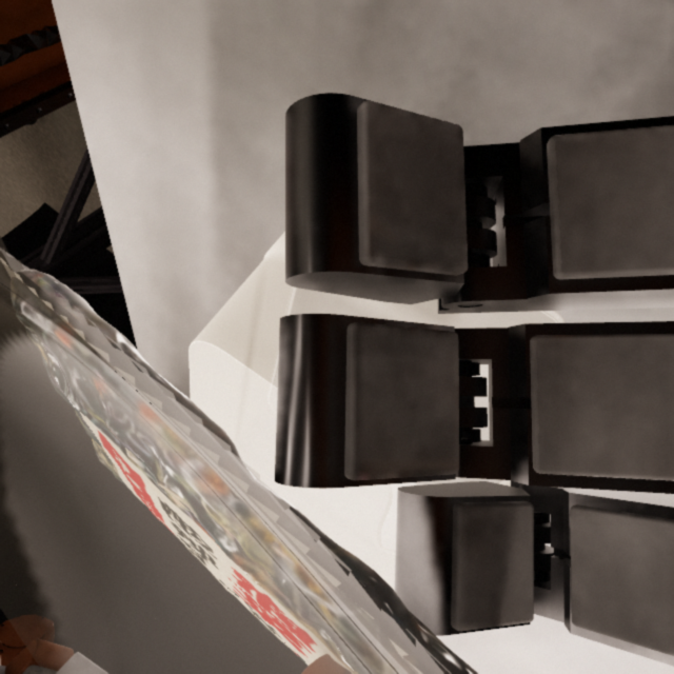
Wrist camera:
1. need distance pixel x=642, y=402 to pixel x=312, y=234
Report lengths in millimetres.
66mm.
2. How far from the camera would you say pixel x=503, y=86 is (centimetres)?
16.1cm.
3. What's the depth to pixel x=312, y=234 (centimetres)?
8.0cm.
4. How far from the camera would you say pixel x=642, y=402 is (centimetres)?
9.3cm.
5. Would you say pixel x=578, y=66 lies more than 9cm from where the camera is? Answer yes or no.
Yes.
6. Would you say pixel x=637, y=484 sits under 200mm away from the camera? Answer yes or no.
Yes.
